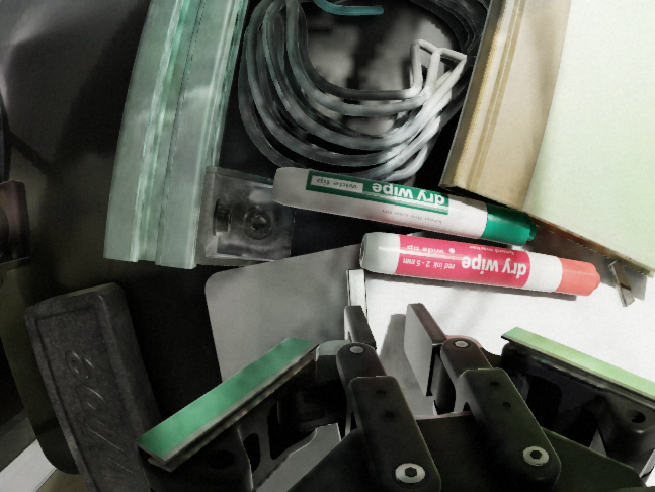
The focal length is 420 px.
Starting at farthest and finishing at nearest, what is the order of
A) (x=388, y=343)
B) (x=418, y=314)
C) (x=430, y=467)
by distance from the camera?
1. (x=388, y=343)
2. (x=418, y=314)
3. (x=430, y=467)

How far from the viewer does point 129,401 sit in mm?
180

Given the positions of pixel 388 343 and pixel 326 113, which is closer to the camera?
pixel 388 343

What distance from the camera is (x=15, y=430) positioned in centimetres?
82.8

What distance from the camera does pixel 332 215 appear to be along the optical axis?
0.218 meters

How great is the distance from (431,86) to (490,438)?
16.8 cm

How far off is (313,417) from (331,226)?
119 millimetres

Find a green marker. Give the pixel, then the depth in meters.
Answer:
[354, 205], 0.175 meters

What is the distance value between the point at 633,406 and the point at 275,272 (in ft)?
0.473

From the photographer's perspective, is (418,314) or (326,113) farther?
(326,113)

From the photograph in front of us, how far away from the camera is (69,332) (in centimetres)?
17.6

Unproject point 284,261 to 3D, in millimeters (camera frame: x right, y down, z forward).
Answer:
(-18, 7, 183)

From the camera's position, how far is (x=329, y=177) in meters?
0.176

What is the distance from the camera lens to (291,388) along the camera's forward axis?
0.107 meters

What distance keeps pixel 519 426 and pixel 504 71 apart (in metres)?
0.145

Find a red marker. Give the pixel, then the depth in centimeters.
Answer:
[520, 274], 17.2 centimeters

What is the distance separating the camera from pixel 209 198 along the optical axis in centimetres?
16.4

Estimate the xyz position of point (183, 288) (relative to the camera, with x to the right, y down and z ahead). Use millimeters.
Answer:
(-74, 22, 210)

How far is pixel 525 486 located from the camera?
63 mm

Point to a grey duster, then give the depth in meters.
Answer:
(73, 370), 0.176 meters
